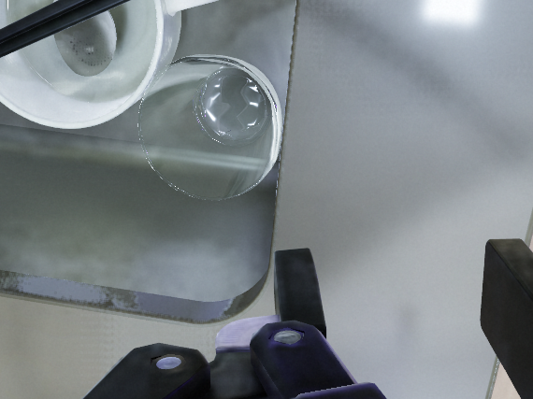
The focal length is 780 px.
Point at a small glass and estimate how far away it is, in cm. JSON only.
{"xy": [191, 124], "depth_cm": 45.5}
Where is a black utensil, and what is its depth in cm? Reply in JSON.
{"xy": [100, 4], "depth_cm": 37.7}
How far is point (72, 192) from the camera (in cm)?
44.9
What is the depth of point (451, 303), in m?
0.301
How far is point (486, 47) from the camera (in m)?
0.262
